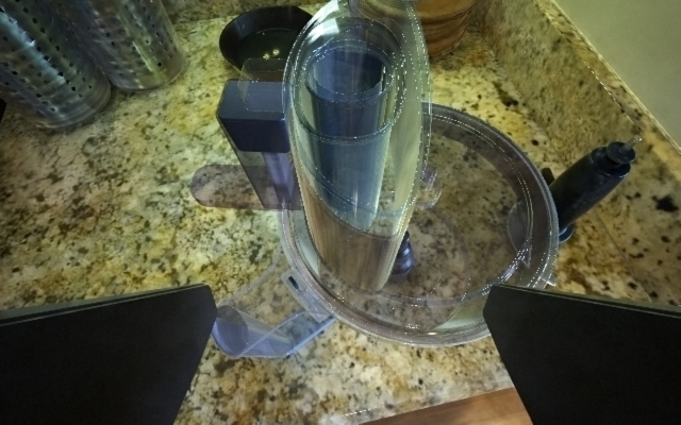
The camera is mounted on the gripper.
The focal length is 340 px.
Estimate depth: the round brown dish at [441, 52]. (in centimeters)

The depth is 52.5 centimeters.

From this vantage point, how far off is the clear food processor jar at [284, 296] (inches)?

Somewhere near 8.6 inches.

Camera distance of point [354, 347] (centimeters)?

33.7 centimeters.

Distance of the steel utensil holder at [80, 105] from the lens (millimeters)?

I'd say 460 millimeters.

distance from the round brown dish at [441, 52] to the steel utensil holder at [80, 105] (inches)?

20.6 inches

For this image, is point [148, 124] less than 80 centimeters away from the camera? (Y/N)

Y.

